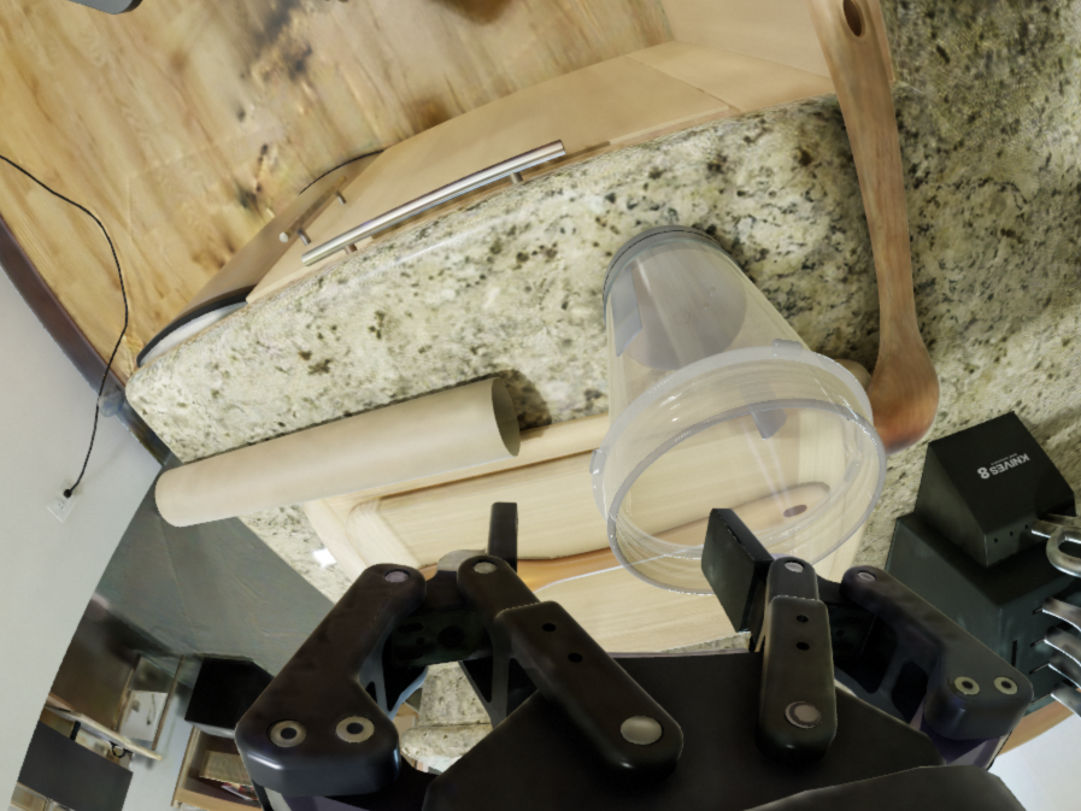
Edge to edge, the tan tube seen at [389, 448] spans 4.6 centimetres.
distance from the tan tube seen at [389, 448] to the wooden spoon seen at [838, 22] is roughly 32.4 centimetres
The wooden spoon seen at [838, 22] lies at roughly 17.1 centimetres from the camera.
